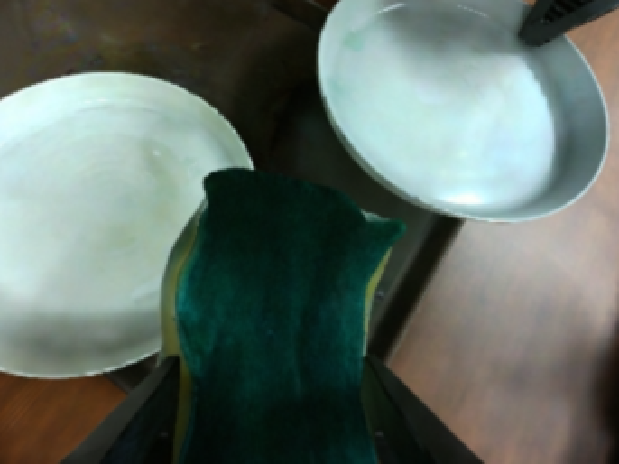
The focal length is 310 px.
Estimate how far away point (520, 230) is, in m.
0.231
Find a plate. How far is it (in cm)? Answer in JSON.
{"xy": [435, 112], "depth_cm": 20.6}
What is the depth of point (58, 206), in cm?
19.4
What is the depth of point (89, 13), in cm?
25.5
